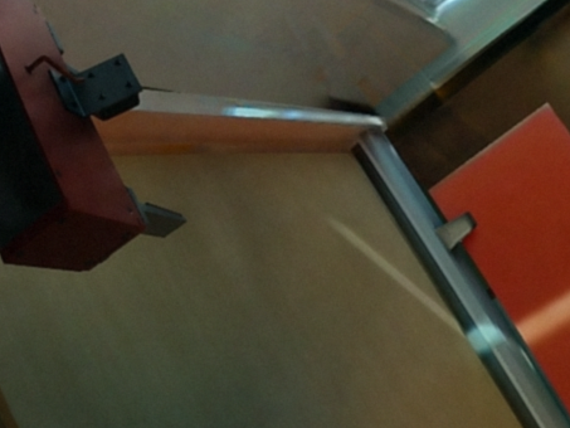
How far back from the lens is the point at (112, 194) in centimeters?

32.1

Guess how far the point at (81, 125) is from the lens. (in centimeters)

33.6

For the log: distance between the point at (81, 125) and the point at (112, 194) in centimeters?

4.5

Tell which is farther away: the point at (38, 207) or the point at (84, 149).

point at (84, 149)

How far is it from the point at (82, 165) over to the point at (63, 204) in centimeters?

4.2

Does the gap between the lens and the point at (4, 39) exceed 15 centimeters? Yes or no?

yes

